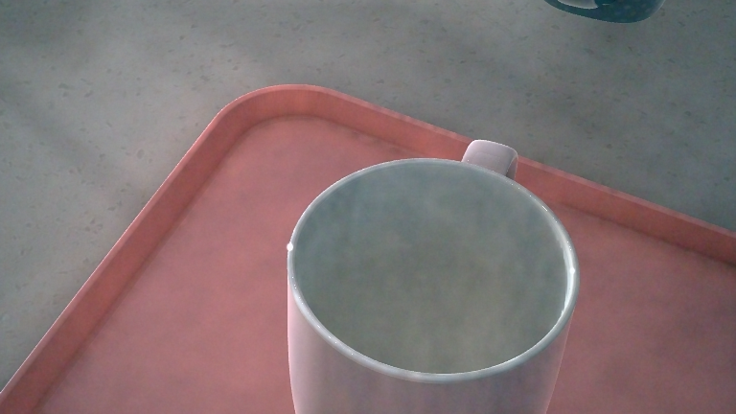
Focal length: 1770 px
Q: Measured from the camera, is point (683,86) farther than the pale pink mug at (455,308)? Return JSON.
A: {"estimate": true}
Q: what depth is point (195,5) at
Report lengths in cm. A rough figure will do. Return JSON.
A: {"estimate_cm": 72}
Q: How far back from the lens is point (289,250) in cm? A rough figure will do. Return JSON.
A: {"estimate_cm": 49}
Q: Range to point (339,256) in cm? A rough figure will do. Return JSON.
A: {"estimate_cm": 52}
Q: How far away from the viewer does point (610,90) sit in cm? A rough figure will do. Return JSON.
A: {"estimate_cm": 70}
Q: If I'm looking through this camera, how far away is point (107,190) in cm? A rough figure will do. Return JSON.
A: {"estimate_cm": 64}
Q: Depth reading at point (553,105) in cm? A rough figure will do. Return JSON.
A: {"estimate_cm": 69}
